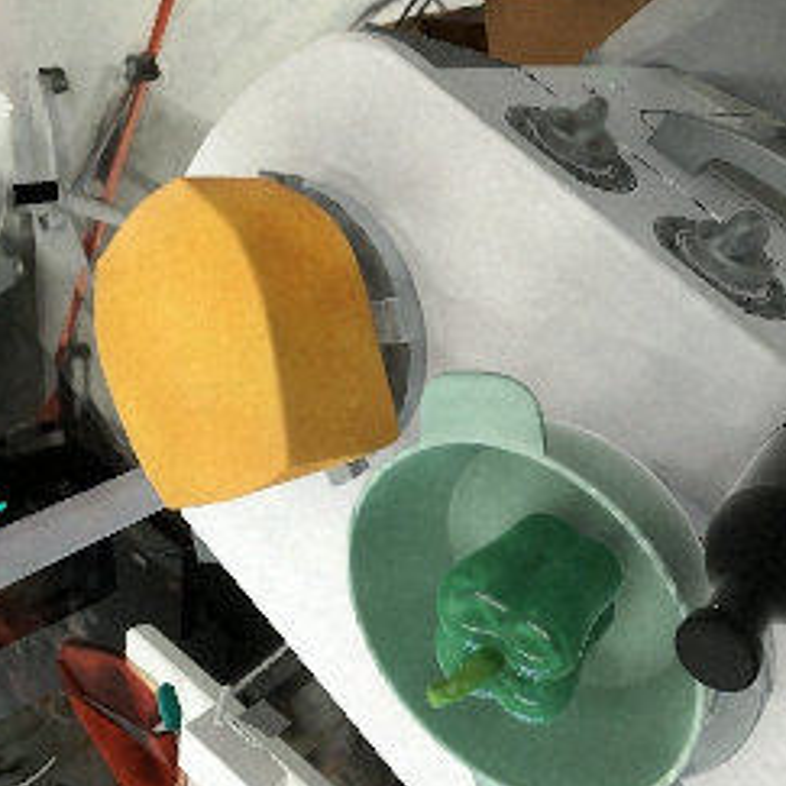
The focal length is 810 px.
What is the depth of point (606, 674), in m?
0.273
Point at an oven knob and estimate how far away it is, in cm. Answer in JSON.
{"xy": [722, 247], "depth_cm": 28.4}
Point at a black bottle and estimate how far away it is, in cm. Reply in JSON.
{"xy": [777, 512], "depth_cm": 19.0}
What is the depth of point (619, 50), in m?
0.493
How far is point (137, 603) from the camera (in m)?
1.463
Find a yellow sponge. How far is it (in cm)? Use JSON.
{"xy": [283, 350], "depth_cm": 27.6}
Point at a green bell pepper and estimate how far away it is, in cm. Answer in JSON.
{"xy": [506, 619], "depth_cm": 22.2}
